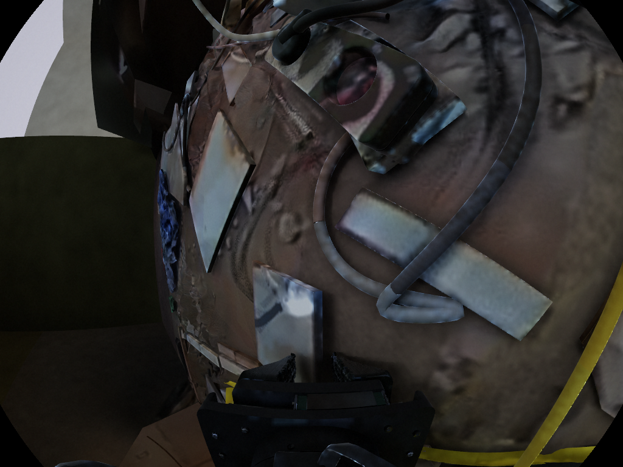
What is the distance between the camera and the crumpled blue cloth at (169, 228) in inches? No need to be exact.
It's roughly 24 inches from the lens.
How much distance separates the camera from the narrow offcut at (480, 284) in inches? No need to be exact.
The camera is 4 inches from the narrow offcut at (480, 284).
Taking point (429, 61) as the closer one, how much farther is point (311, 196) in inches? No need to be exact.
Approximately 3 inches.
